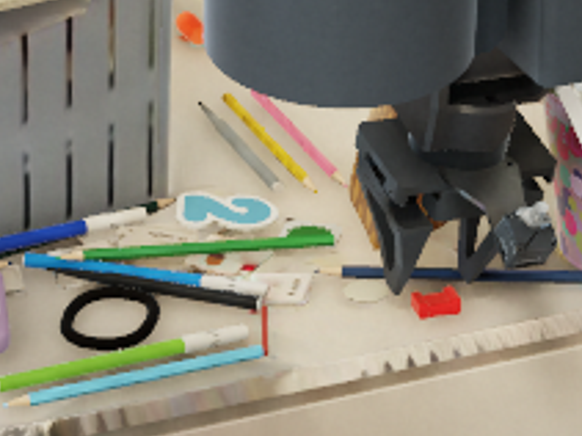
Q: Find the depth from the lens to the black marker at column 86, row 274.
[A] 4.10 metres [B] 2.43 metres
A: B
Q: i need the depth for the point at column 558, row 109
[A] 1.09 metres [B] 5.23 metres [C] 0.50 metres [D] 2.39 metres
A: D
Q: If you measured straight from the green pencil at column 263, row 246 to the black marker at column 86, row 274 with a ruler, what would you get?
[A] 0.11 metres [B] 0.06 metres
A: A
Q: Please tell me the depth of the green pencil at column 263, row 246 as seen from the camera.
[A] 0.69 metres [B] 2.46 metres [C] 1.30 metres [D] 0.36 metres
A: B
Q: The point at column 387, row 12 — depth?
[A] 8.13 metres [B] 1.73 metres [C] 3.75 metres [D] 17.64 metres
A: B
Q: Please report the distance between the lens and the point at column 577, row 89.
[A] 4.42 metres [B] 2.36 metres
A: B
